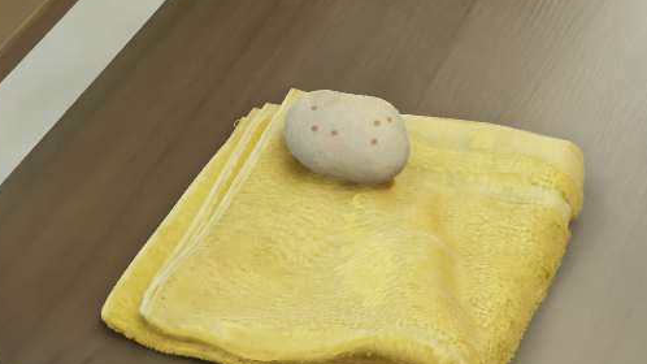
How far back from the lens is point [416, 51]? Tell me briefly. Answer: Point [416, 51] sits about 999 millimetres away.
From the camera's point of view, is the yellow towel near [291, 235] more than 2000 millimetres away? Return a boolean. Answer: false
Which is the more distant of point [383, 245] and point [266, 42]? Tell me briefly. Answer: Probably point [266, 42].
